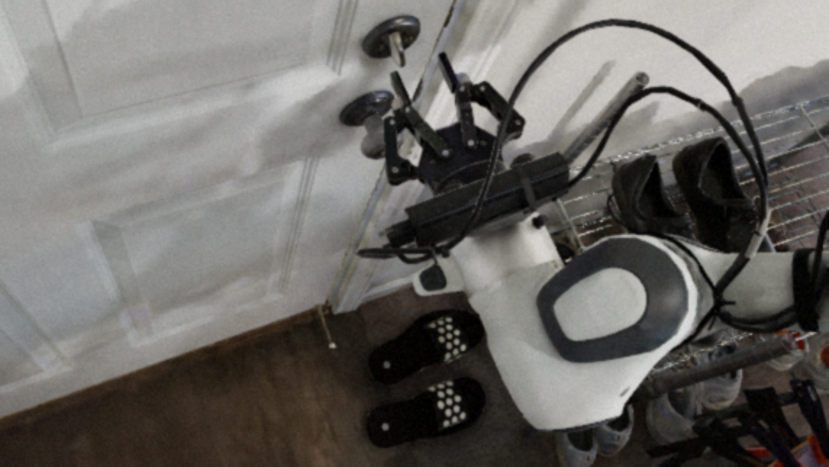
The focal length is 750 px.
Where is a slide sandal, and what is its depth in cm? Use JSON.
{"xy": [432, 416], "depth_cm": 163.7}
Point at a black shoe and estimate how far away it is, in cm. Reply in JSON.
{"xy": [651, 203], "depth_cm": 125.5}
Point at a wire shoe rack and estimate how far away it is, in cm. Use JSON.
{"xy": [641, 392], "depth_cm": 119.1}
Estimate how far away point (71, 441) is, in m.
1.524
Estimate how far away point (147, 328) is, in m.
1.328
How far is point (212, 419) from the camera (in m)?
1.586
